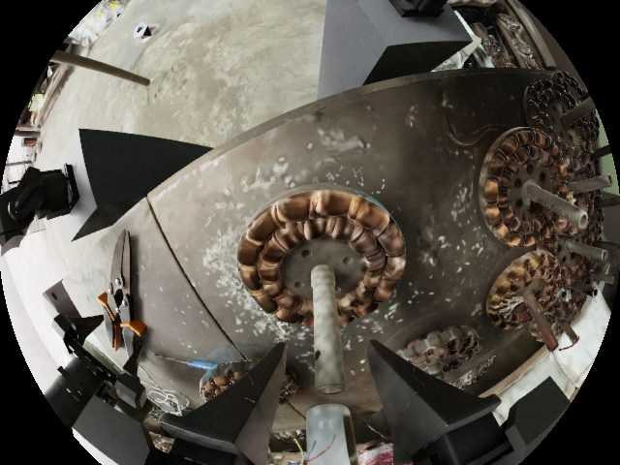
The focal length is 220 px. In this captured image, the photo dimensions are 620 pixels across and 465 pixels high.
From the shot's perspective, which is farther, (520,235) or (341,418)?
(341,418)

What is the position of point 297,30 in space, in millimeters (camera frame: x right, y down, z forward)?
(-63, -1058, 773)

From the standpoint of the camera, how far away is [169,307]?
0.757 ft

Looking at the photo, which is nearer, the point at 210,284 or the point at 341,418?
the point at 210,284

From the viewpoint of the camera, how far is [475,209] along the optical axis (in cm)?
19.5

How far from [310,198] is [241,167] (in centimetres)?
8.9

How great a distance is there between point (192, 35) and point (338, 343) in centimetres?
162.6

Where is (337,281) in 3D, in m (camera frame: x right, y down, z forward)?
(0.023, 0.040, 0.173)

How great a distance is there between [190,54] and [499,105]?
1460 millimetres

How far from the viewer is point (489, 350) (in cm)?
26.8

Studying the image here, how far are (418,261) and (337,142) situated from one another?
5.82 inches

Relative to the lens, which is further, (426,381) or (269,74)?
(269,74)

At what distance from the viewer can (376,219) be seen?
0.450 feet

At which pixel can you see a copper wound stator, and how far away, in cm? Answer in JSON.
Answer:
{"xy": [355, 263], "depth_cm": 16.4}

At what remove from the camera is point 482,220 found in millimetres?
199

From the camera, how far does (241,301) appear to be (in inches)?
8.84

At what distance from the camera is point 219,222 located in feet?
0.655

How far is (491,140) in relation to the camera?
172 mm
